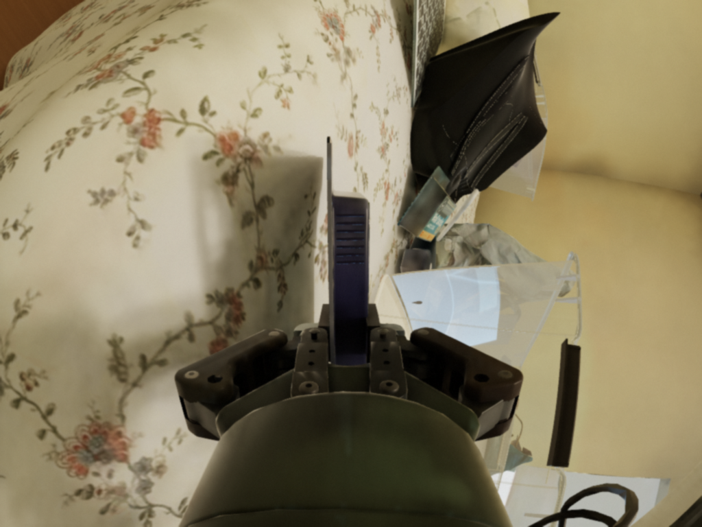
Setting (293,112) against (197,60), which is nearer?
(197,60)

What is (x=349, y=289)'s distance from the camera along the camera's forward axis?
17.2 cm

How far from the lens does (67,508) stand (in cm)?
9.5

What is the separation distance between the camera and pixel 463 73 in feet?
1.497

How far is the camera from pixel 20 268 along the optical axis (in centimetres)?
10.1

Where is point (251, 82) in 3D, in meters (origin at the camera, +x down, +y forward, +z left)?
(-0.112, 0.182, 0.062)

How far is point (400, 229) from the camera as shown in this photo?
0.532m

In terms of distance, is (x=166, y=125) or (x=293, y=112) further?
(x=293, y=112)

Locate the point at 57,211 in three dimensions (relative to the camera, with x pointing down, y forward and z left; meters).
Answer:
(-0.024, 0.113, 0.136)

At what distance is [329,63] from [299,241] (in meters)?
0.151

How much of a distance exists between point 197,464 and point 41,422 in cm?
10.6

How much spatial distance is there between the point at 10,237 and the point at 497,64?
59.6 centimetres

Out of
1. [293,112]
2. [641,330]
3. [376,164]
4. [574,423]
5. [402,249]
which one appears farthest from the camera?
[641,330]

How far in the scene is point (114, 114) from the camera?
13.0 centimetres

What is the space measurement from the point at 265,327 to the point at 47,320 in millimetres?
138

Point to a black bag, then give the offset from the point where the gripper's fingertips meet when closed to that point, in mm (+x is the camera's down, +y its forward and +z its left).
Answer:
[467,130], offset (-258, 316, -199)

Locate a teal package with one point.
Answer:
(428, 224)

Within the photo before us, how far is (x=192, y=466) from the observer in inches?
6.76

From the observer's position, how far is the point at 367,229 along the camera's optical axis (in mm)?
166
